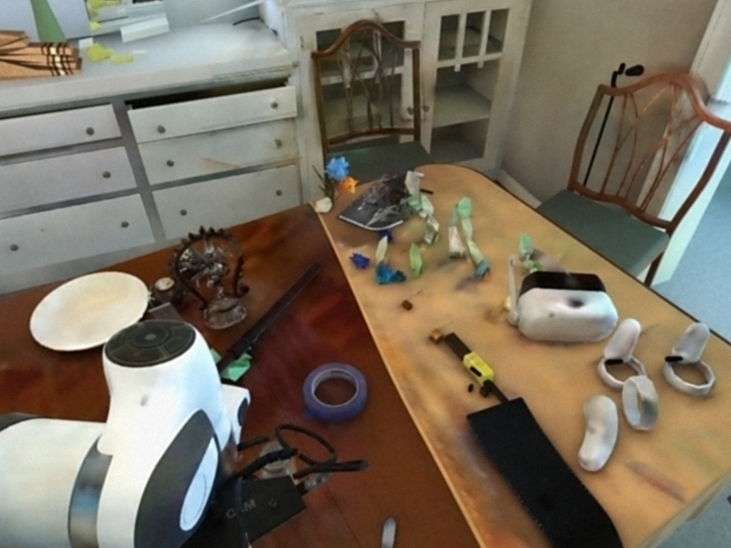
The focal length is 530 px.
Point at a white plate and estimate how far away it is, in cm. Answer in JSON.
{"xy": [95, 321], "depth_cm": 106.1}
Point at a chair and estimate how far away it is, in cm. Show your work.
Location: (366, 166)
Edges: (317, 108), (419, 95)
Size in the image = √((419 - 317)² + (108 - 95)²) = 103 px
Physical size ≈ 44.5 cm
Distance from the camera = focal length · physical size / size in the image = 530 · 44.5 / 103 = 229.0 cm
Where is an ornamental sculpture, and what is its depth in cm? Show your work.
Location: (227, 305)
Edges: (192, 294), (244, 254)
Size in the image = √((244 - 192)² + (294 - 254)²) = 66 px
Physical size ≈ 12.6 cm
Distance from the camera = focal length · physical size / size in the image = 530 · 12.6 / 66 = 101.2 cm
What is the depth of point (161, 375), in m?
0.40
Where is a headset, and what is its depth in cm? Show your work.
Location: (563, 312)
Edges: (510, 292), (609, 297)
Size in the image = √((609 - 510)² + (297 - 292)²) = 99 px
Physical size ≈ 18.3 cm
Distance from the camera = focal length · physical size / size in the image = 530 · 18.3 / 99 = 98.0 cm
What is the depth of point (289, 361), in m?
1.00
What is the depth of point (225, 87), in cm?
204.9
